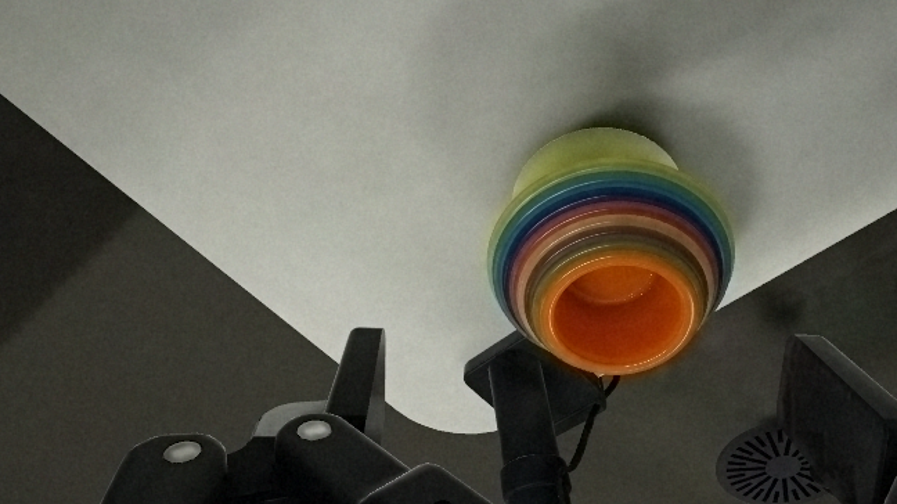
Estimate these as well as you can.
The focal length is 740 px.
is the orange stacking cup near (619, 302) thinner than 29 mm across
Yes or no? no
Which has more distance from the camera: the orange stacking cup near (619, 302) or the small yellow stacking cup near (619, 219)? the orange stacking cup
